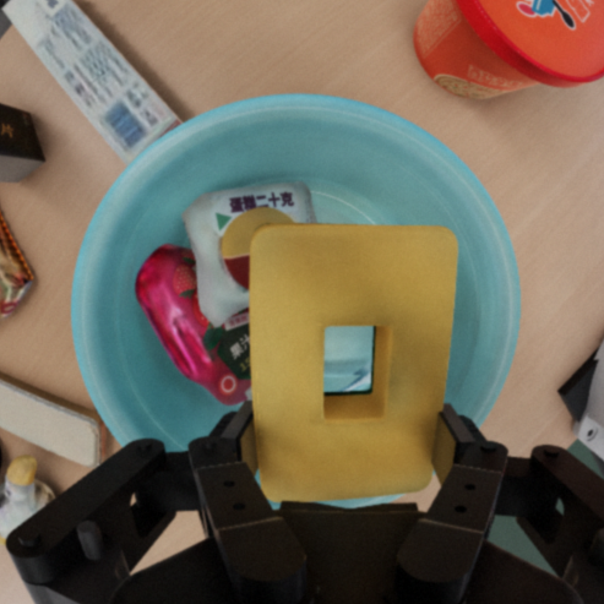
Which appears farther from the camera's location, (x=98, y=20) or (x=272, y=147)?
(x=98, y=20)

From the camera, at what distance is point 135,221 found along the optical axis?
0.619ft

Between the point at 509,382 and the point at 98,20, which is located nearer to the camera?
the point at 98,20

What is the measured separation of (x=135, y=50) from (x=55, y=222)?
13.8cm

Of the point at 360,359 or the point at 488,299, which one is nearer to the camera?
the point at 488,299

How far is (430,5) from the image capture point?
19.1cm

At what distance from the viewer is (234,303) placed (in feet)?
0.77

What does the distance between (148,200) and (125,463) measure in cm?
13.5

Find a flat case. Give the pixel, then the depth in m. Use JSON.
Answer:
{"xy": [63, 437], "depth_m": 0.275}

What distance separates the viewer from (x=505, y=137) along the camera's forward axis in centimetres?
25.6

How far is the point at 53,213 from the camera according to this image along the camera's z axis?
0.833 feet

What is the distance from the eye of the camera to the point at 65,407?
0.911 feet

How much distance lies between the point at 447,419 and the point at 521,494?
0.128ft

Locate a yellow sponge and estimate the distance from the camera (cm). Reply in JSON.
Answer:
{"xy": [388, 428], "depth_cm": 13.1}

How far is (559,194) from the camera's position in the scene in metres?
0.27

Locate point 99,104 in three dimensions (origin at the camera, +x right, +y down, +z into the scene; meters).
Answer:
(-0.122, -0.116, 0.195)

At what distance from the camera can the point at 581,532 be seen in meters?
0.06

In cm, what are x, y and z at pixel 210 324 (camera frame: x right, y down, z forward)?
(-5.6, 1.3, 23.5)

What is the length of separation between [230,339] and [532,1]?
26.3 cm
